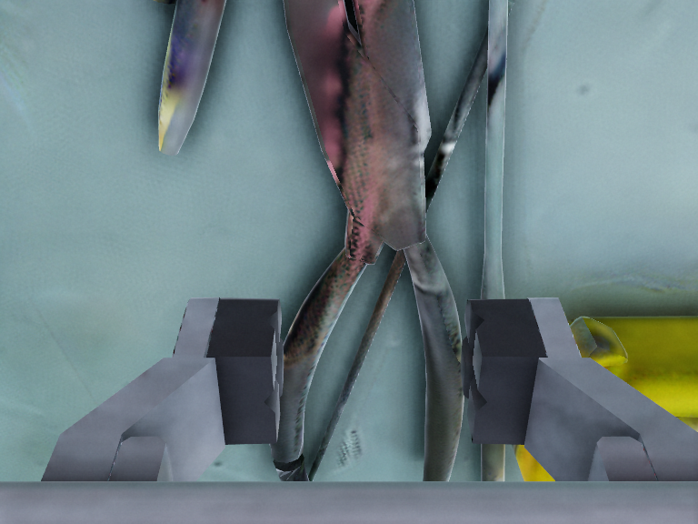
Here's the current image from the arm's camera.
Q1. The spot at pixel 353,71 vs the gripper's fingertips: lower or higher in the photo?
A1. higher

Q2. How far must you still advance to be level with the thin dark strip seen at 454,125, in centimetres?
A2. 5.1 cm

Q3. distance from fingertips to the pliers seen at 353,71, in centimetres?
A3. 5.2 cm

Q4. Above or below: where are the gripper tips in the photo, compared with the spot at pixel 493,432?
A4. above

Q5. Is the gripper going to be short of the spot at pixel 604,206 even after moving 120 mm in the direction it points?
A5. no

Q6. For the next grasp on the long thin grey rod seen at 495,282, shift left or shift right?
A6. right

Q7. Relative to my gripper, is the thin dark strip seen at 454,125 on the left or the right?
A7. right

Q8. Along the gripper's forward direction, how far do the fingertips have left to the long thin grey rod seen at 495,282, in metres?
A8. 0.049 m

